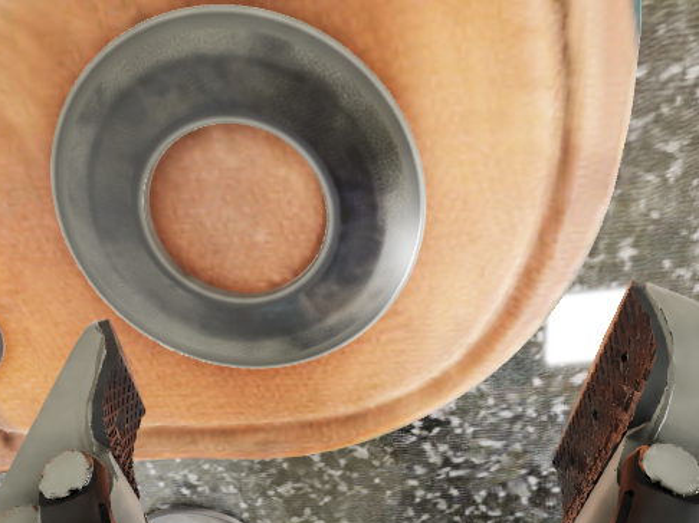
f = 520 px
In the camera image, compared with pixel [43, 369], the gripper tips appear higher.
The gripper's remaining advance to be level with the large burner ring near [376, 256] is 5.3 cm.
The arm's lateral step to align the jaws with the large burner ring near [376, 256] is 0.9 cm right.
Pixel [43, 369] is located 16.7 cm from the end effector's fingertips.
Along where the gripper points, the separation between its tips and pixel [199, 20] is 7.7 cm.
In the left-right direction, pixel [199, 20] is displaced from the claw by 5.0 cm left.
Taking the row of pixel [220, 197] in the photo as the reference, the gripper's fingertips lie below it.
